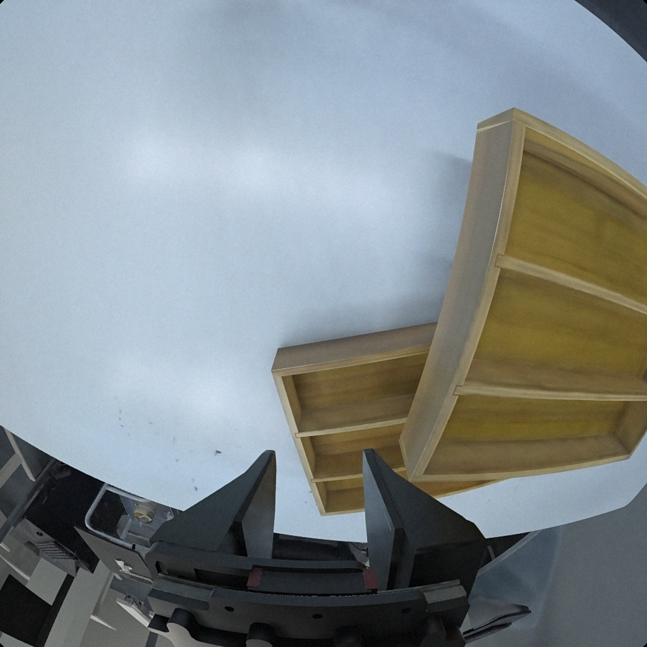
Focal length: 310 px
From where the picture was taken, the wooden utensil box located at (522,285) is about 16 cm away.
The camera's distance to the point at (584,286) comes out to 12 cm.
Seen from the camera, the point at (430,465) lies at a depth of 18 cm.
Relative to the point at (344,566), the point at (440,474) is further back by 11 cm.
The camera is separated from the point at (470,555) by 6 cm.
